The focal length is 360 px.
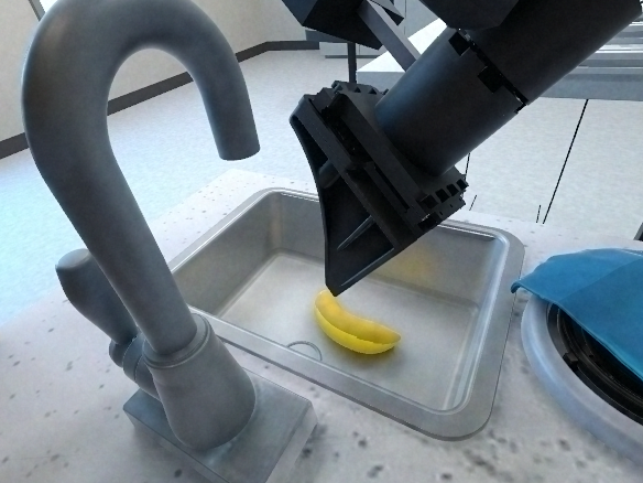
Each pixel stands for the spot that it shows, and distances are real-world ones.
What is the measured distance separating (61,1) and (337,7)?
14.0cm

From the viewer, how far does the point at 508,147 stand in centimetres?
173.7

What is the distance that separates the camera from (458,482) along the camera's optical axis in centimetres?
16.3

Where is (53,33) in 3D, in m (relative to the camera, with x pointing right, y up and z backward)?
(-0.066, 0.051, -0.088)

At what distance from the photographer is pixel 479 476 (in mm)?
164

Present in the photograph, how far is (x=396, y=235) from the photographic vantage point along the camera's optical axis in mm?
192

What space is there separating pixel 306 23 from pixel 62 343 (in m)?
0.263

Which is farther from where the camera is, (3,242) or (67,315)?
(3,242)

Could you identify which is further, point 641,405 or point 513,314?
point 513,314

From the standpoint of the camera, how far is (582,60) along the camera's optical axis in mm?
162

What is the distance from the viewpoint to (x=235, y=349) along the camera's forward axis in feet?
0.766

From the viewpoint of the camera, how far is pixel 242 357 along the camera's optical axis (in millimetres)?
228

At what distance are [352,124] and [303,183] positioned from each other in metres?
0.209

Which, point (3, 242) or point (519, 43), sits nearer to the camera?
point (519, 43)

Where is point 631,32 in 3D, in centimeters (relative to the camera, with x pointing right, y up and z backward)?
(36.3, 24.4, -43.4)

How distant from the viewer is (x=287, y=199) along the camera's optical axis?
0.386 meters

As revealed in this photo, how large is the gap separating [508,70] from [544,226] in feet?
0.599
